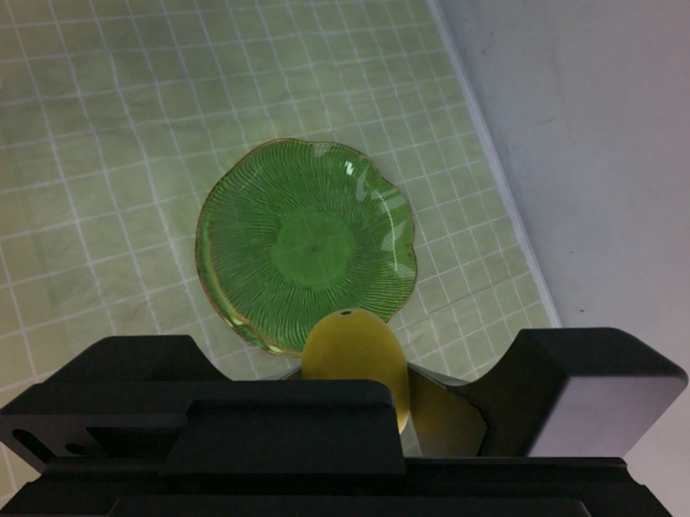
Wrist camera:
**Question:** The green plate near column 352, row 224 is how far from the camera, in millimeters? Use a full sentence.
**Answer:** The depth of the green plate near column 352, row 224 is 289 millimeters.

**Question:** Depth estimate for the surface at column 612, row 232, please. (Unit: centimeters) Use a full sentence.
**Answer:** From where the picture was taken, the surface at column 612, row 232 is about 25.6 centimeters away.

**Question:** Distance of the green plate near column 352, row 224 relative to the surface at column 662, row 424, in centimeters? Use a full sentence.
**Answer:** A string stretched from the surface at column 662, row 424 to the green plate near column 352, row 224 would measure 42.8 centimeters.

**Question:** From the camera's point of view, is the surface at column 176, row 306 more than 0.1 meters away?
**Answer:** Yes

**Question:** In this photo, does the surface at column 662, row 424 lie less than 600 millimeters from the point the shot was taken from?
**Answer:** Yes

